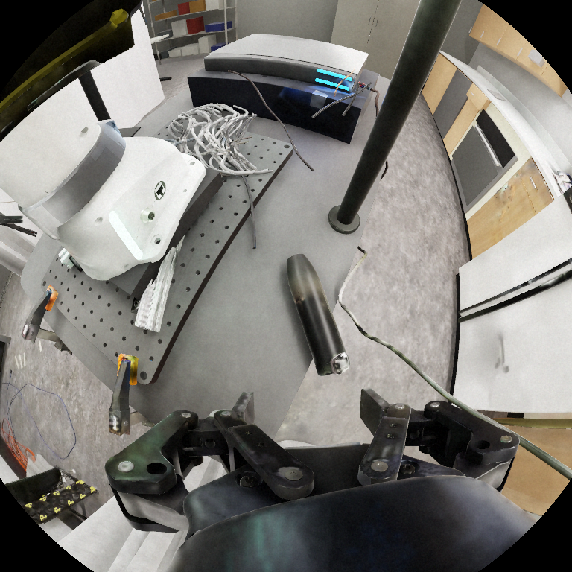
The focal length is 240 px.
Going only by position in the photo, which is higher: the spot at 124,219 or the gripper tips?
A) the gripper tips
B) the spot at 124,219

B

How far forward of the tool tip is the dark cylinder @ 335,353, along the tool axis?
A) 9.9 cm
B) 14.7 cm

A

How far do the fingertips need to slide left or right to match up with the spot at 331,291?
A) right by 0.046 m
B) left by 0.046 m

A

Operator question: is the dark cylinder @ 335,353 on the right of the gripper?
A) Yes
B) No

A

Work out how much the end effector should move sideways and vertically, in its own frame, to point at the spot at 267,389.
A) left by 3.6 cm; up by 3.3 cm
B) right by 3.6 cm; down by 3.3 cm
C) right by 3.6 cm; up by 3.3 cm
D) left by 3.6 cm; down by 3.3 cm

D

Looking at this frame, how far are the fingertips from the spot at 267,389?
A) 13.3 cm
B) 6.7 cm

A

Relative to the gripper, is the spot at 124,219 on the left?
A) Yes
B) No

A

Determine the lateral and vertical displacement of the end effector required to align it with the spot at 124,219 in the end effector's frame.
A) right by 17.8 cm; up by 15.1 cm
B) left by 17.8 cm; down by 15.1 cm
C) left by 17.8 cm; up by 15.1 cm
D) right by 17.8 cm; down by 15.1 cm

C

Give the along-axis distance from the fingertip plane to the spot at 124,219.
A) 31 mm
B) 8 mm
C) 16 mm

A

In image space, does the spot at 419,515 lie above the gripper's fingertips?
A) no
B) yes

A

